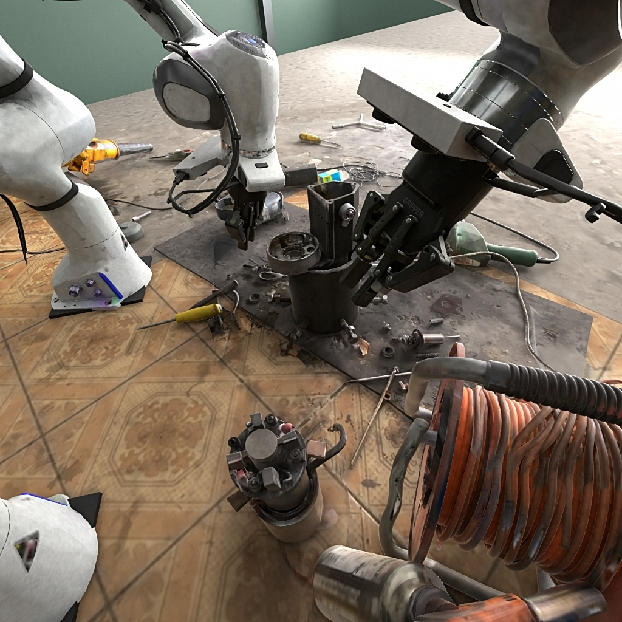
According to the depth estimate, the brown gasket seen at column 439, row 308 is 690 millimeters from the camera.
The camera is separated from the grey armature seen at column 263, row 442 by 314 millimeters.
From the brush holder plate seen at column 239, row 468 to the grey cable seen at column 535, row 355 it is 491 millimeters.
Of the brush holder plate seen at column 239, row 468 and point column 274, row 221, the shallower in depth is the brush holder plate seen at column 239, row 468.
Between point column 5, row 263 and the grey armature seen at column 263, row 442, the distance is 1022 millimeters.
